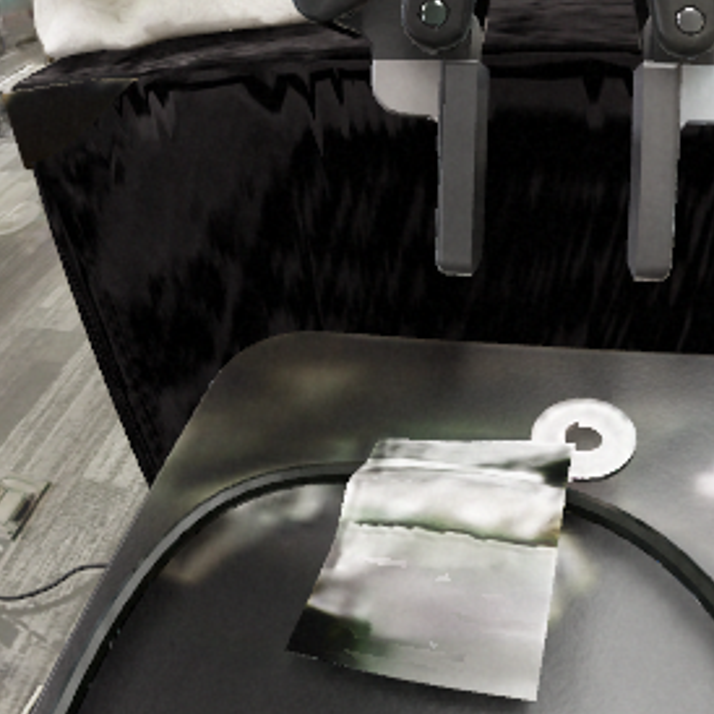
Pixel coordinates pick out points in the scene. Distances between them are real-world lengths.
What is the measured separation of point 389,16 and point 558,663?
0.368ft

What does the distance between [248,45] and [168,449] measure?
0.744 feet

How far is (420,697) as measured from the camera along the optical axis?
10.4 centimetres

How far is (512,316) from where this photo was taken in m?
0.284

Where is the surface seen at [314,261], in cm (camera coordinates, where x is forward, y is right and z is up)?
(28.5, -1.8, 3.8)

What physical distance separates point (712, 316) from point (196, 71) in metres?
0.224

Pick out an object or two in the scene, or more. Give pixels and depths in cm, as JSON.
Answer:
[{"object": "washer", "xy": [598, 459], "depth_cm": 13.1}]

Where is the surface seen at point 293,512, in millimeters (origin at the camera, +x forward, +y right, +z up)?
(137, -13, -30)

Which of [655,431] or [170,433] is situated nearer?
[655,431]

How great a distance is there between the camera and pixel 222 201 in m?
0.277

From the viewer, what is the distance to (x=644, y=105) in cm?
10.4

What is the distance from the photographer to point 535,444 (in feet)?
0.439

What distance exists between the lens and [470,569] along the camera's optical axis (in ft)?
0.379

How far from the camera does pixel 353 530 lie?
0.126 m

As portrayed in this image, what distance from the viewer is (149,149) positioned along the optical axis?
26.9 cm

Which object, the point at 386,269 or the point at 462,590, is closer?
the point at 462,590

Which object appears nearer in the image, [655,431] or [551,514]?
[551,514]

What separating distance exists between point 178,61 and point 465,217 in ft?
0.597
